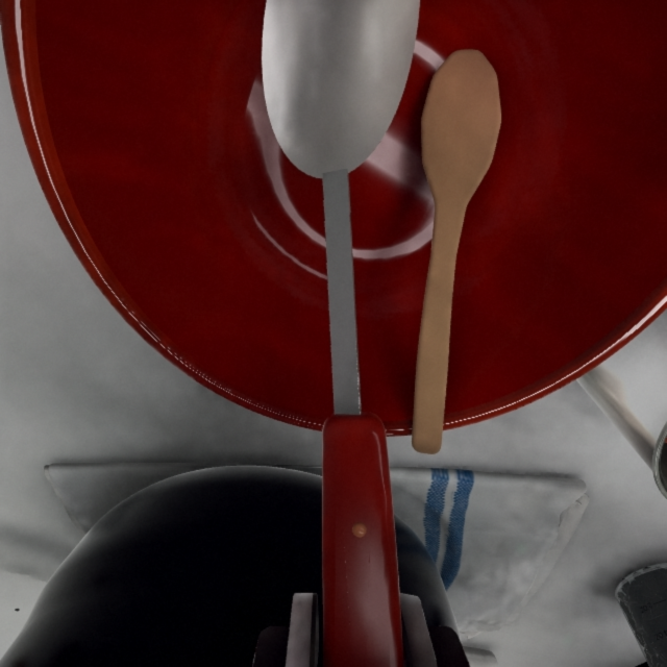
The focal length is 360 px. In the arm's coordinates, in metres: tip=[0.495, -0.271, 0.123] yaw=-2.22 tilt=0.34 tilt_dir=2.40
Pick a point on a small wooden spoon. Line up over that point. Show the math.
Small wooden spoon: pixel (466, 119)
Going straight down, the gripper lands at: (351, 371)
Error right in the picture ≈ 0.032 m
Error up in the picture ≈ 0.107 m
Picture right, in the arm's axes = (cos(yaw), sin(yaw)) = (cos(-2.22), sin(-2.22)) = (-0.605, -0.797)
Picture up, in the arm's axes = (-sin(yaw), cos(yaw)) = (0.797, -0.605)
Move = error right · picture right + error up · picture up = 0.032 · (-0.605, -0.797) + 0.107 · (0.797, -0.605) = (0.066, -0.090) m
New position = tip + move = (0.495, -0.271) + (0.066, -0.090) = (0.561, -0.361) m
Length of the move = √(0.066² + (-0.090)²) = 0.112 m
Lined up to begin with (within 0.02 m)? 0.112 ≥ 0.02, so no
